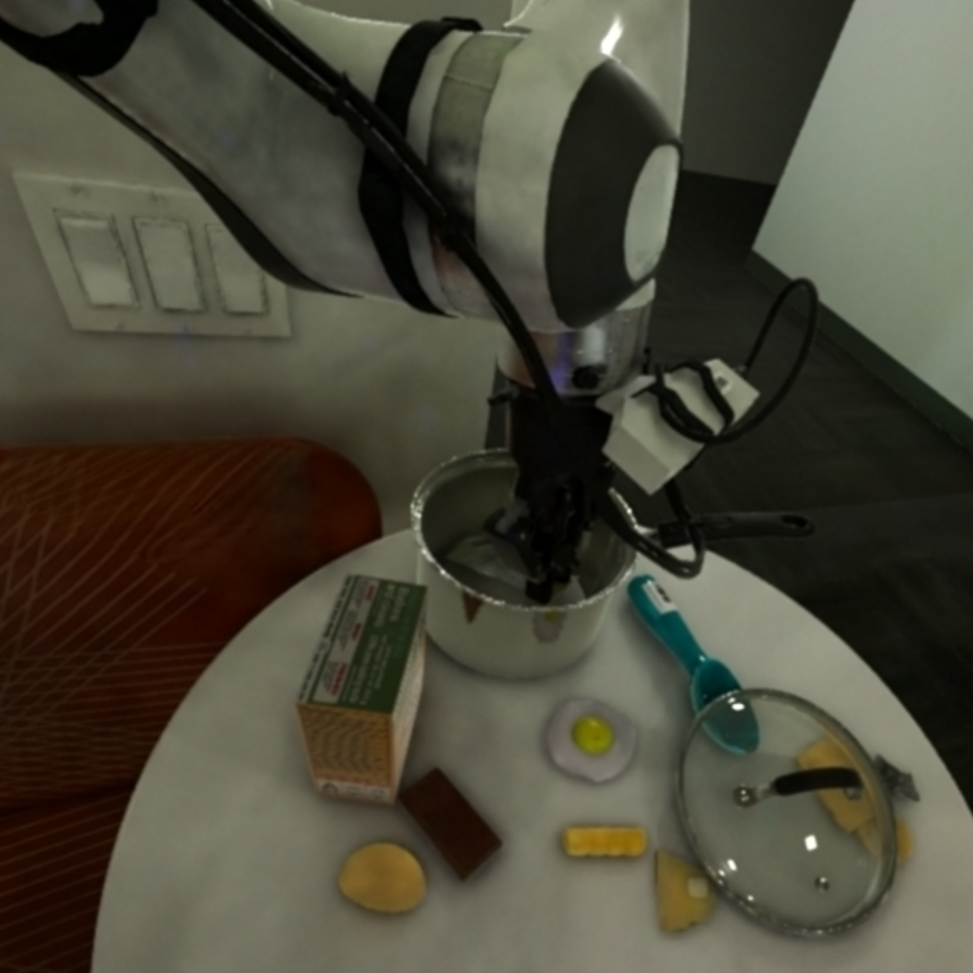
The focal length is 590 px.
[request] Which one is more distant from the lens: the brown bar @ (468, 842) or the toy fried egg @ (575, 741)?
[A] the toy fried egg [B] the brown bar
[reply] [A] the toy fried egg
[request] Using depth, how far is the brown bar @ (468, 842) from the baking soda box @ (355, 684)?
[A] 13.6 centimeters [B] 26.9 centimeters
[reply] [A] 13.6 centimeters
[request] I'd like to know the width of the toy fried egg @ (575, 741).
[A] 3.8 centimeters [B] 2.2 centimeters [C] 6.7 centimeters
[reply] [C] 6.7 centimeters
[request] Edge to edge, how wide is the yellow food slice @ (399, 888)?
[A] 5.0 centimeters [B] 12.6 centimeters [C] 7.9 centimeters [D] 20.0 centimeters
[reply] [A] 5.0 centimeters
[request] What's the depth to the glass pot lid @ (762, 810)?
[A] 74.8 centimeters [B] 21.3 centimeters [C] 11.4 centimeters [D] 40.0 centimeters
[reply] [D] 40.0 centimeters
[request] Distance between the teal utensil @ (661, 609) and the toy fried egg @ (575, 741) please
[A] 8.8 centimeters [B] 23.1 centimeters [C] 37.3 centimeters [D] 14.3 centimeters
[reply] [D] 14.3 centimeters
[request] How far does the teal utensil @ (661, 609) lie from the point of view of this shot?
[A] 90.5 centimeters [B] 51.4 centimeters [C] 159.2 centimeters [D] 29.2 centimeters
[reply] [B] 51.4 centimeters
